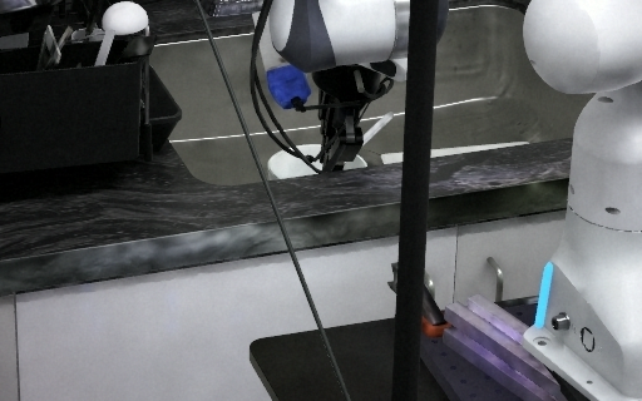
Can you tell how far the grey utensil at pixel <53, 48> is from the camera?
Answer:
2.27m.
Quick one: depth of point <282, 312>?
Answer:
2.39m.
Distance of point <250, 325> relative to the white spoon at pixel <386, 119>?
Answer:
0.41m.
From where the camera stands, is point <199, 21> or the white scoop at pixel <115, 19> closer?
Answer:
The white scoop at pixel <115, 19>.
